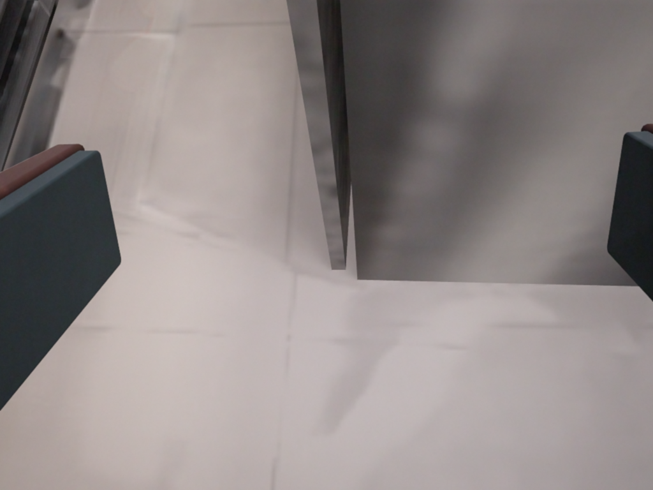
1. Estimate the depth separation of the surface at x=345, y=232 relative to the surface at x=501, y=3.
44.3 centimeters.
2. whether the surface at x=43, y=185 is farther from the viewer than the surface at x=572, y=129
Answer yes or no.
No.
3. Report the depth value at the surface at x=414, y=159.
55.8 centimeters.
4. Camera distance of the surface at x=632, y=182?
8.7 centimeters.
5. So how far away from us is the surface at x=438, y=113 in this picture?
49.1 centimeters.
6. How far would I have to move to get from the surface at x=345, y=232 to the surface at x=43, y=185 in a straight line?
75.0 centimeters.
